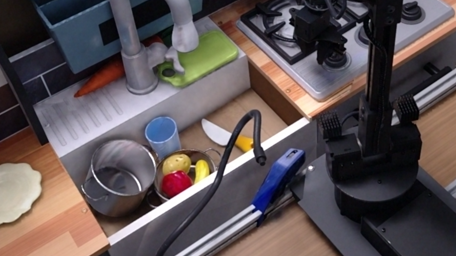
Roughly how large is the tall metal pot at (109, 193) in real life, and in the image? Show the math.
True size ≈ 11.0 cm
Edges: (105, 214), (133, 141)
Apparent size = √((133 - 105)² + (214 - 141)²) = 78 px
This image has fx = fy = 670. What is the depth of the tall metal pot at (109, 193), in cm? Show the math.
Depth = focal length · true size / apparent size = 670 · 11.0 / 78 = 94.5 cm
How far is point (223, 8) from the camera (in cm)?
114.1
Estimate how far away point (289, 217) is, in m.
0.86
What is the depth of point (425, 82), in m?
1.07
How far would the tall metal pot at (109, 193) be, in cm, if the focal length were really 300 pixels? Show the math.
Depth = focal length · true size / apparent size = 300 · 11.0 / 78 = 42.3 cm
